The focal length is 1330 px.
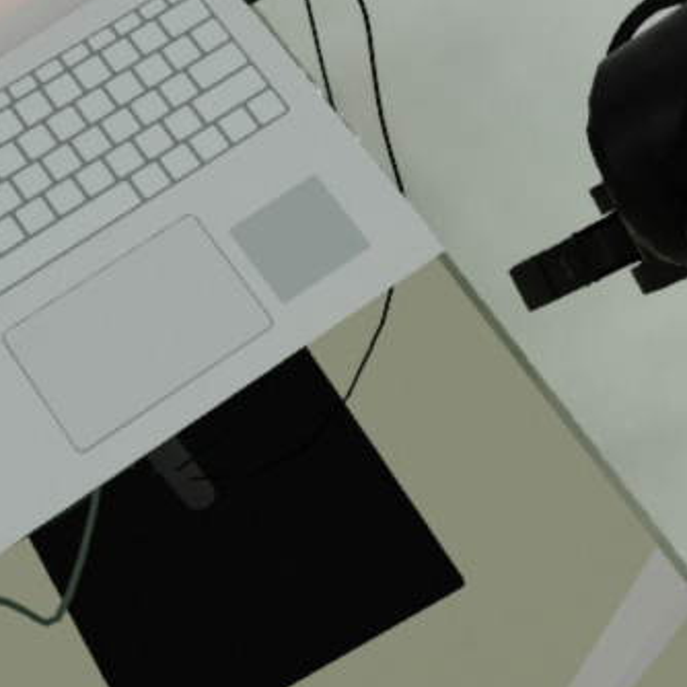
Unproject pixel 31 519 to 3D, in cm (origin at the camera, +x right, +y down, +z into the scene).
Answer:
(-15.7, 8.9, 67.8)

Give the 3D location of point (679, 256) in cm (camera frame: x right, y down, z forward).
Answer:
(10.9, -2.8, 42.6)

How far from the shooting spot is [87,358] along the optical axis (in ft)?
2.316

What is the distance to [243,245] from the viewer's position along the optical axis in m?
0.724

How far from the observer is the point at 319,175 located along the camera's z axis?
736mm

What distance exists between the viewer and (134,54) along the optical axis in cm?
76.8

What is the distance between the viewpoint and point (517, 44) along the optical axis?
3.160 ft

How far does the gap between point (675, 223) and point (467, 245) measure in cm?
48.5

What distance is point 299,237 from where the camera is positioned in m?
0.723

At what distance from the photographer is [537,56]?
95.6 cm

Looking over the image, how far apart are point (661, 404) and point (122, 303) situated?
34.3cm

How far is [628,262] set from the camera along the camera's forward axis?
63.4cm

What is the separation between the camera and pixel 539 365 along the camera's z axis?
0.852m

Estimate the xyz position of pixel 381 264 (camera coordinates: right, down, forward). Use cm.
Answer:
(2.1, -4.2, 71.6)
